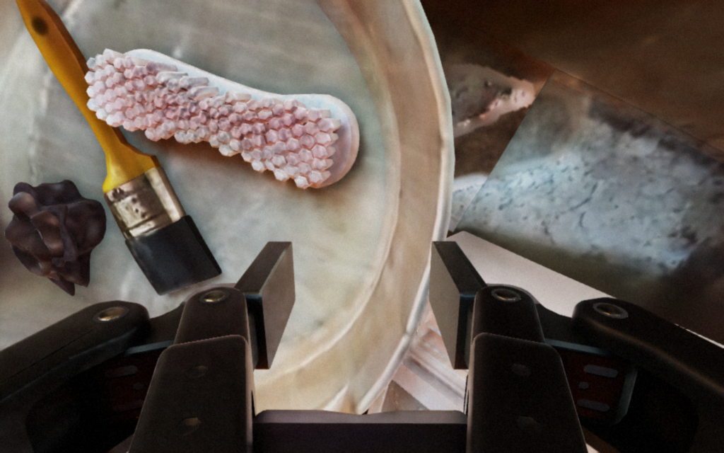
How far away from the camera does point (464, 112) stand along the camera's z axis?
0.241 m

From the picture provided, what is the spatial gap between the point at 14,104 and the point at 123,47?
10.1 cm

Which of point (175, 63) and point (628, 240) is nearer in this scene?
point (175, 63)

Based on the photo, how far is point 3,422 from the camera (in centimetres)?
5.2

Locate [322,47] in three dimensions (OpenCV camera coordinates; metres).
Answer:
(-0.025, -0.113, 0.226)

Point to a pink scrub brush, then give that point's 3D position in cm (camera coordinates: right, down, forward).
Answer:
[155,85], at (-12.2, -8.3, 21.2)

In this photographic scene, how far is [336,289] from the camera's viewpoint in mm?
271

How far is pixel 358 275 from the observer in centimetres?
26.5

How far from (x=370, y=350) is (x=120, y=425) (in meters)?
0.162

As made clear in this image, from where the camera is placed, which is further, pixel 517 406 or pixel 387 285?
pixel 387 285

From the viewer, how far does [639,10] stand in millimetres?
156

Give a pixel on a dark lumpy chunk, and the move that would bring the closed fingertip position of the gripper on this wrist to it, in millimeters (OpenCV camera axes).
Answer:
(54, 248), offset (-217, 2, 128)

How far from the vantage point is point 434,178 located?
170 millimetres

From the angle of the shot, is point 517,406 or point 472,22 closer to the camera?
point 517,406

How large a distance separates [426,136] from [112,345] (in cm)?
14.6

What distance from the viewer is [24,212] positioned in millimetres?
248

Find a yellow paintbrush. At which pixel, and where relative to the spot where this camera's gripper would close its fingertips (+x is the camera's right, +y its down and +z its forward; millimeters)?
(140, 173), offset (-158, -51, 131)

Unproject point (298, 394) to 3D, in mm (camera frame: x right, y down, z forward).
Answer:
(-44, 117, 250)

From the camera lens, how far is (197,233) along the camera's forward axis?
0.268m
